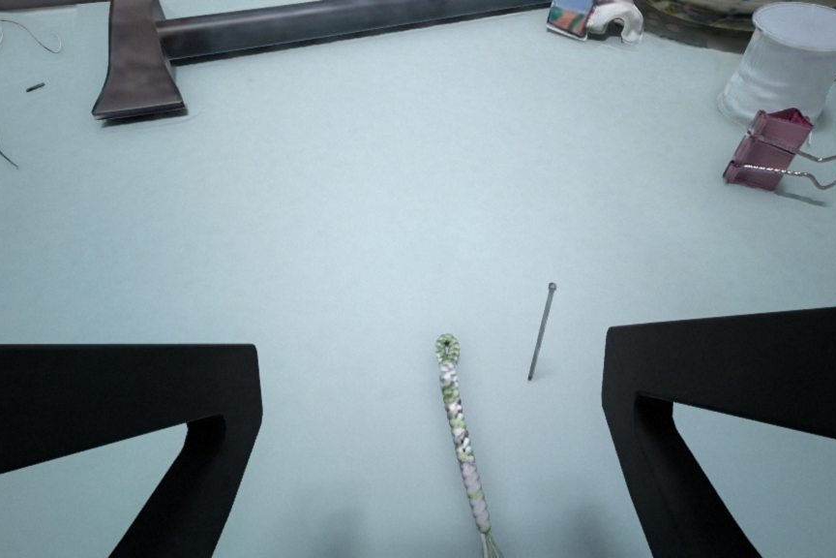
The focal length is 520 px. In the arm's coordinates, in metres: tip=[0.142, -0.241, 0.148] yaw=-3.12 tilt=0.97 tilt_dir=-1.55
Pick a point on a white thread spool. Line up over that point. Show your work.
White thread spool: pixel (788, 70)
Spot straight below the gripper: (433, 507)
Error right in the picture ≈ 0.160 m
Error up in the picture ≈ 0.186 m
Picture right, in the arm's axes = (cos(yaw), sin(yaw)) = (cos(-3.12), sin(-3.12)) = (-1.000, -0.022)
Picture up, in the arm's axes = (-sin(yaw), cos(yaw)) = (0.022, -1.000)
Move = error right × picture right + error up × picture up = 0.160 × (-1.000, -0.022) + 0.186 × (0.022, -1.000) = (-0.156, -0.190) m
Target = tip + move = (0.142, -0.241) + (-0.156, -0.190) = (-0.014, -0.431) m
Distance to move = √((-0.156)² + (-0.190)²) = 0.246 m
Lined up to begin with (within 0.02 m)? 0.246 ≥ 0.02, so no
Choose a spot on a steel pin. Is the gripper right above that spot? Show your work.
Steel pin: pixel (548, 306)
Spot straight below the gripper: (433, 507)
Error right in the picture ≈ 0.031 m
Error up in the picture ≈ 0.042 m
Picture right, in the arm's axes = (cos(yaw), sin(yaw)) = (cos(-3.12), sin(-3.12)) = (-1.000, -0.022)
Picture up, in the arm's axes = (-sin(yaw), cos(yaw)) = (0.022, -1.000)
Move = error right × picture right + error up × picture up = 0.031 × (-1.000, -0.022) + 0.042 × (0.022, -1.000) = (-0.030, -0.043) m
Target = tip + move = (0.142, -0.241) + (-0.030, -0.043) = (0.112, -0.284) m
Distance to move = √((-0.030)² + (-0.043)²) = 0.052 m
Lined up (within 0.02 m)? 0.052 ≥ 0.02, so no
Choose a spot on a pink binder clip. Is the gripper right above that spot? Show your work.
Pink binder clip: pixel (764, 146)
Spot straight below the gripper: (433, 507)
Error right in the picture ≈ 0.138 m
Error up in the picture ≈ 0.142 m
Picture right, in the arm's axes = (cos(yaw), sin(yaw)) = (cos(-3.12), sin(-3.12)) = (-1.000, -0.022)
Picture up, in the arm's axes = (-sin(yaw), cos(yaw)) = (0.022, -1.000)
Move = error right × picture right + error up × picture up = 0.138 × (-1.000, -0.022) + 0.142 × (0.022, -1.000) = (-0.135, -0.145) m
Target = tip + move = (0.142, -0.241) + (-0.135, -0.145) = (0.007, -0.386) m
Distance to move = √((-0.135)² + (-0.145)²) = 0.198 m
Lined up (within 0.02 m)? 0.198 ≥ 0.02, so no
